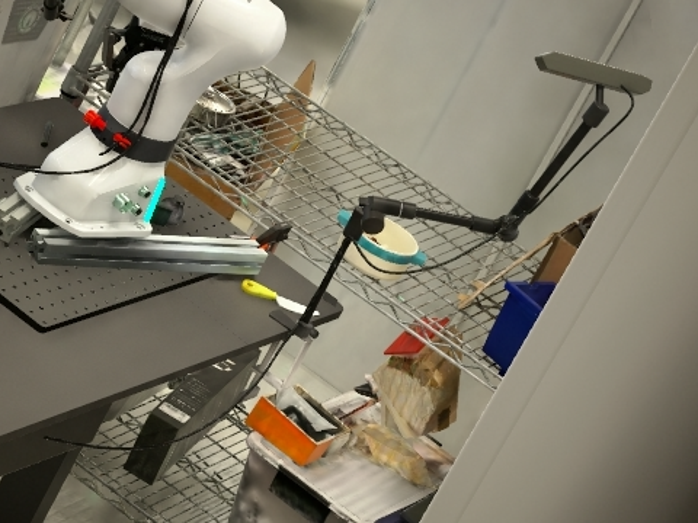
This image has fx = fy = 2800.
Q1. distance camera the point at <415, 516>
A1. 4.75 m

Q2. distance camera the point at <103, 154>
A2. 3.96 m

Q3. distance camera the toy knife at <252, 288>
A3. 4.17 m

